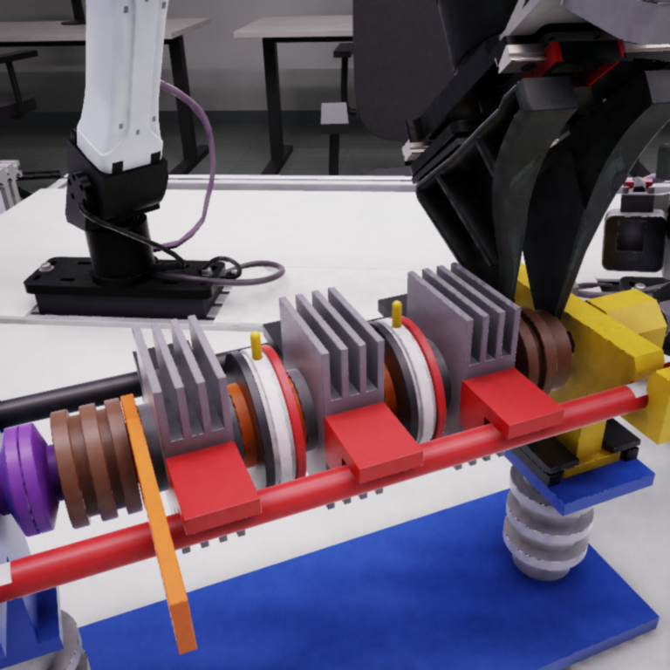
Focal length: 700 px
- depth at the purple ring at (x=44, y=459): 26.0 centimetres.
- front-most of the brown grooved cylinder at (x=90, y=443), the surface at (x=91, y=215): The brown grooved cylinder at (x=90, y=443).
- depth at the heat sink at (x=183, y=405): 24.9 centimetres.
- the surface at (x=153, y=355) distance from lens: 32.1 centimetres.
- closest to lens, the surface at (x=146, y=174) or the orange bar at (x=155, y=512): The orange bar at (x=155, y=512).
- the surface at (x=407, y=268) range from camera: 79.9 centimetres.
